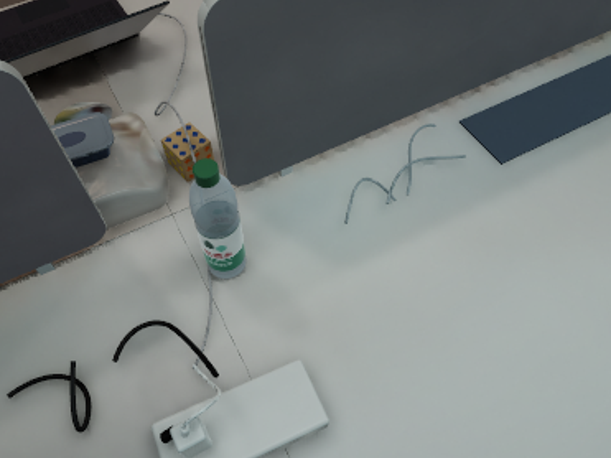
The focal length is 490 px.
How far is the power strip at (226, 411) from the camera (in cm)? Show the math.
Real size ≈ 19.6 cm
Edges: (156, 445), (307, 373)
Size in pixels = √((307 − 156)² + (445 − 373)²) = 167 px
Depth = focal length × real size / size in pixels = 490 × 19.6 / 167 = 57.5 cm
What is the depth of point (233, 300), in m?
0.70
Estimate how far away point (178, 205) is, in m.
0.79
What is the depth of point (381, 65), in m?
0.71
